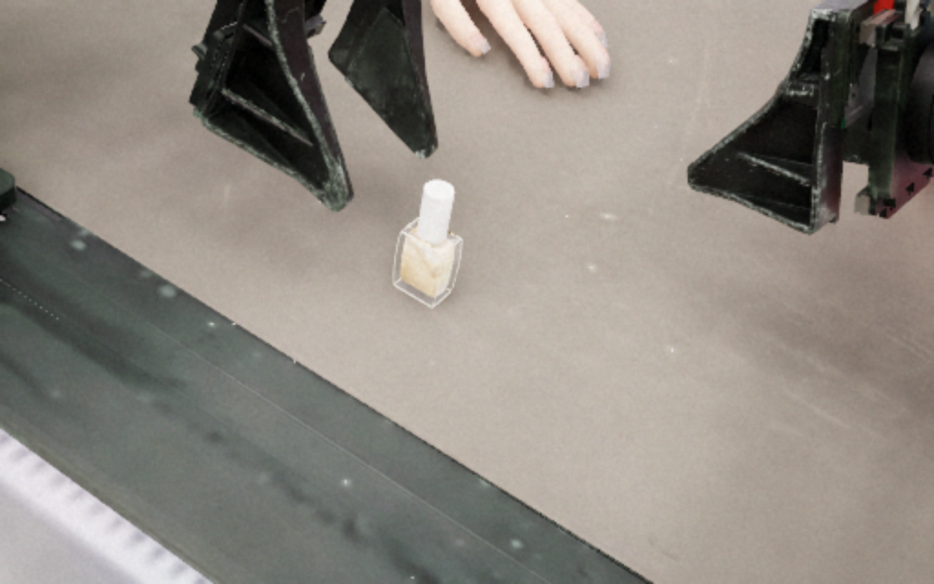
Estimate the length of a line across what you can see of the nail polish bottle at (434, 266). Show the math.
Physical span ≈ 3.4 cm
Opposite edges: (396, 250), (455, 276)
Span in the image = √((455 − 396)² + (276 − 250)²) = 64 px
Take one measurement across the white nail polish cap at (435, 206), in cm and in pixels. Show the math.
Physical span ≈ 3.1 cm
Opposite edges: (430, 242), (440, 180)
Span in the image = √((440 − 430)² + (242 − 180)²) = 63 px
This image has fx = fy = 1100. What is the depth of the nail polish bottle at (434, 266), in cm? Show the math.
Depth = focal length × physical span ÷ span in the image = 1100 × 3.4 ÷ 64 = 58.4 cm
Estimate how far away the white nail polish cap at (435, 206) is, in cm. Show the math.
Depth = focal length × physical span ÷ span in the image = 1100 × 3.1 ÷ 63 = 54.1 cm
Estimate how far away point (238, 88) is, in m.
0.500
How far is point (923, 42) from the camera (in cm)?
46.0
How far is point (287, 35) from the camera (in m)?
0.467
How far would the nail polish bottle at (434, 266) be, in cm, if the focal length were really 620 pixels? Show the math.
Depth = focal length × physical span ÷ span in the image = 620 × 3.4 ÷ 64 = 32.9 cm
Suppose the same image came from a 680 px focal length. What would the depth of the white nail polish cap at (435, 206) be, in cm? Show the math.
Depth = focal length × physical span ÷ span in the image = 680 × 3.1 ÷ 63 = 33.5 cm
